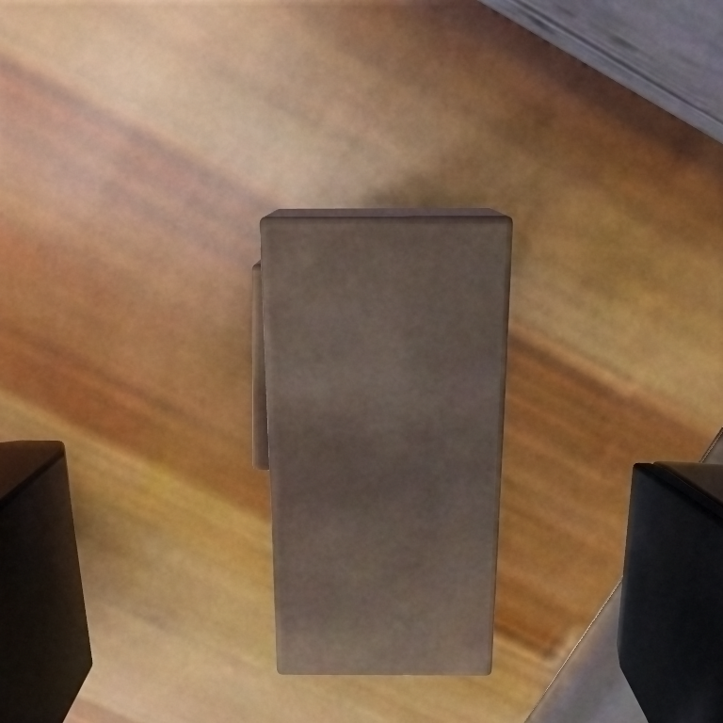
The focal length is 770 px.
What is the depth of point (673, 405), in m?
0.154
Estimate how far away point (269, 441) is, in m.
0.093
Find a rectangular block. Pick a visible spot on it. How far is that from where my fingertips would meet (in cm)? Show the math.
Where the fingertips would meet: at (356, 545), depth ≈ 7.6 cm
Rectangular block: at (393, 427), depth ≈ 9.2 cm
Forward = object depth − fingertip depth = 9.2 − 7.6 = 1.6 cm
Right of the fingertips ≈ 0.4 cm
Down from the fingertips ≈ -1.0 cm
Distance = √(forward² + right² + down²) = √(1.6² + 0.4² + (-1.0)²) = 1.9 cm
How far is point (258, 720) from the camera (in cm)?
17.4
